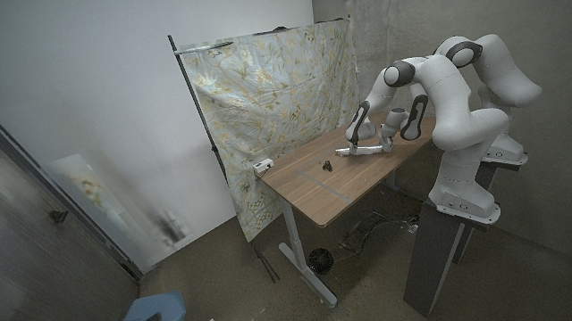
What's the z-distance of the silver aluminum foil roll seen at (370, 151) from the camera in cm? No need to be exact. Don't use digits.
one hundred thirty-one centimetres
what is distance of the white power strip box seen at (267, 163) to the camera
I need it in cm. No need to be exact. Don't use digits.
one hundred forty centimetres
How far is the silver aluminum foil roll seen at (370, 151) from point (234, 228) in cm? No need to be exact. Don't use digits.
one hundred sixty-seven centimetres
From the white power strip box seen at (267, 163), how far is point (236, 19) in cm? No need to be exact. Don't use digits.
one hundred thirty-eight centimetres
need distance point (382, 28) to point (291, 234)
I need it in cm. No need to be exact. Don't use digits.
one hundred ninety centimetres
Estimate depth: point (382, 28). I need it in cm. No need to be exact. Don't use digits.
one hundred sixty-four centimetres
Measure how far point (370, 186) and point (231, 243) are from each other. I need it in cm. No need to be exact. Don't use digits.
one hundred fifty-seven centimetres
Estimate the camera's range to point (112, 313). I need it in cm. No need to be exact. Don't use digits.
one hundred twenty-nine centimetres
